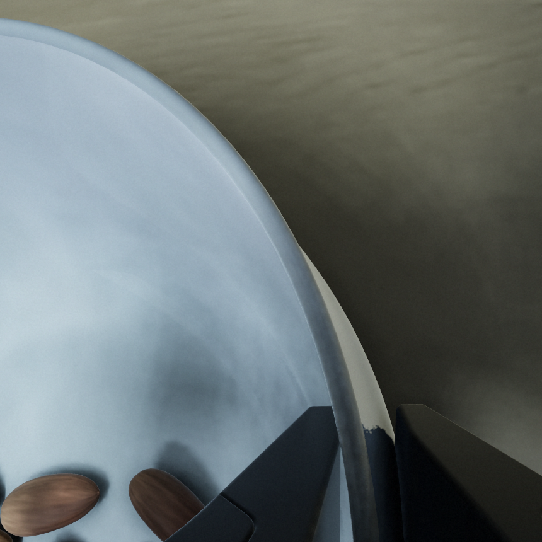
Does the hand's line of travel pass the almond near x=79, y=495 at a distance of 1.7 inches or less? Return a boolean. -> False
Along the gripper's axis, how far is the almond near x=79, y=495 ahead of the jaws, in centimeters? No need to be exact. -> 4 centimeters
